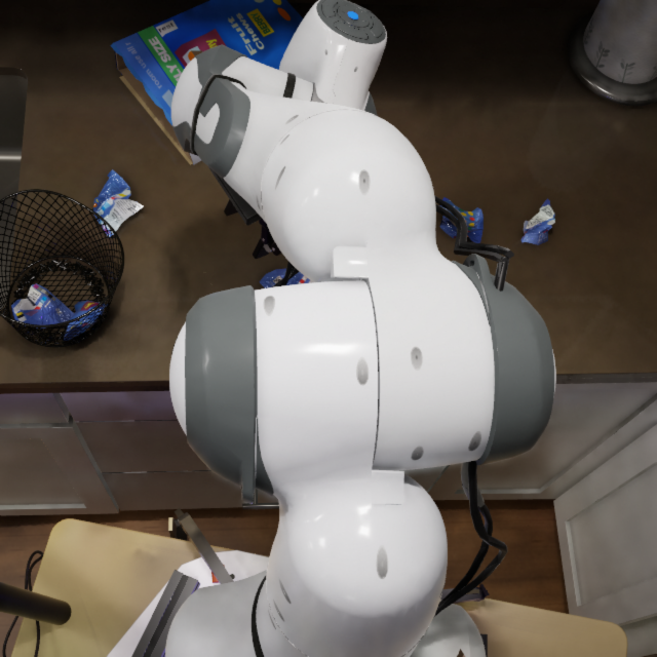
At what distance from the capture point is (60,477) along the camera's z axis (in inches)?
66.77

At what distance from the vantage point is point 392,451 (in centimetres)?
51.9

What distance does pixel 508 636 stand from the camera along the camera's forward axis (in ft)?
3.84

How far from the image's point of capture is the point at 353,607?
51.8cm

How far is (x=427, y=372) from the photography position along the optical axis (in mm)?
506

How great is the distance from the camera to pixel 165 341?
123.2 cm

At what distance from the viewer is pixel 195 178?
1.33m

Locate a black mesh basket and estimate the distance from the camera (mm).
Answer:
(101, 291), 1247 mm

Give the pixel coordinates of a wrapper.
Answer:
(540, 236)

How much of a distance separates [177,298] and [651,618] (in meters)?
0.99

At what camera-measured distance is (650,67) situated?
1405mm

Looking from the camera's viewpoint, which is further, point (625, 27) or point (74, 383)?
point (625, 27)

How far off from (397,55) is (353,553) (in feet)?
3.51

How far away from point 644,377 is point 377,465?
85.7cm

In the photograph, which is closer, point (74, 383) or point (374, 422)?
point (374, 422)

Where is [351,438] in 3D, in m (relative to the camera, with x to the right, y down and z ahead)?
(0.012, 0.058, 0.510)

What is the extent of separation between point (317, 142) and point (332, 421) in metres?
0.17

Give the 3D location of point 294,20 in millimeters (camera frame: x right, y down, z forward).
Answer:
(-49, -443, 1382)

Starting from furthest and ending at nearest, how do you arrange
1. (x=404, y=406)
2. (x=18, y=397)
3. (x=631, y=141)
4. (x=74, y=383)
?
1. (x=631, y=141)
2. (x=18, y=397)
3. (x=74, y=383)
4. (x=404, y=406)

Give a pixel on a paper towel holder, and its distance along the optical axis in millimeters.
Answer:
[579,67], 1447 millimeters
